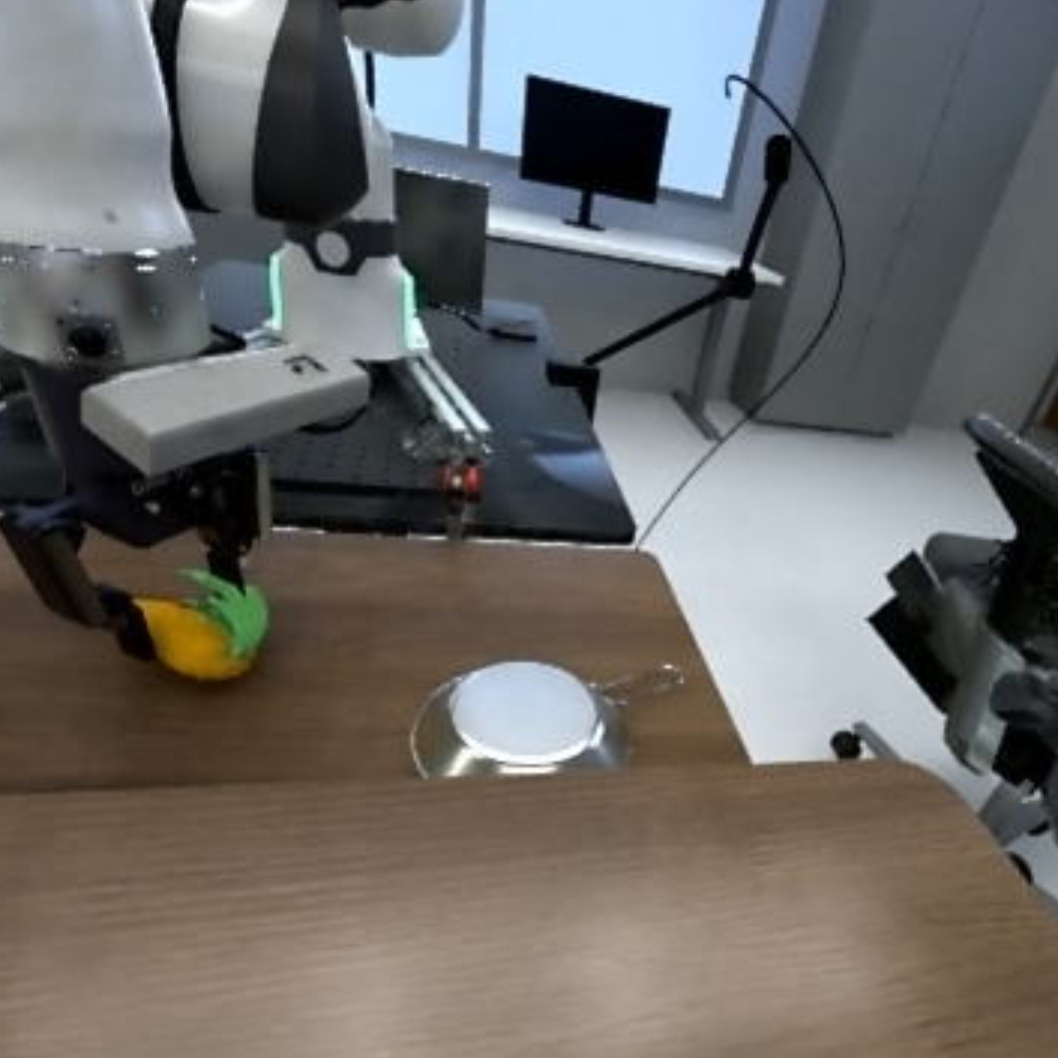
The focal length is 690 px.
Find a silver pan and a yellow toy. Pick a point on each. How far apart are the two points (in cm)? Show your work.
Silver pan: pixel (502, 735), depth ≈ 39.9 cm
Yellow toy: pixel (202, 645), depth ≈ 40.4 cm
Offset in the image plane ≈ 18.5 cm
Depth offset = 40.4 - 39.9 = 0.5 cm
Straight-line distance = sqrt(offset in the image plane^2 + depth offset^2) = sqrt(18.5^2 + 0.5^2) = 18.5 cm
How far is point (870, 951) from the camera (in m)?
0.21
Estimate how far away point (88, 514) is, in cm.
34.7
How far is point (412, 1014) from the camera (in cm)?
17.2
